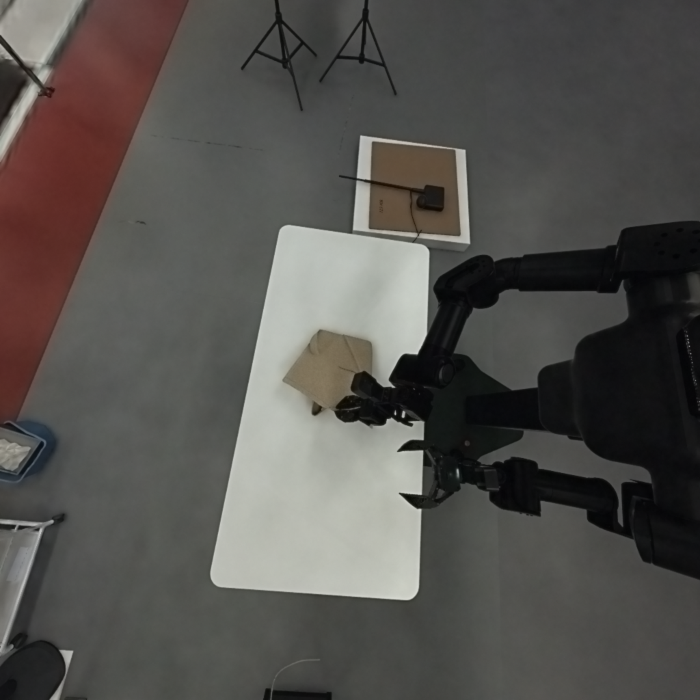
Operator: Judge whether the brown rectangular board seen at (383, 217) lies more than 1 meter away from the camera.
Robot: yes
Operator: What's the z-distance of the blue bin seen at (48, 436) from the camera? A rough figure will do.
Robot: about 1.5 meters
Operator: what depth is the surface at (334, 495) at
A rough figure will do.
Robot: about 0.8 meters
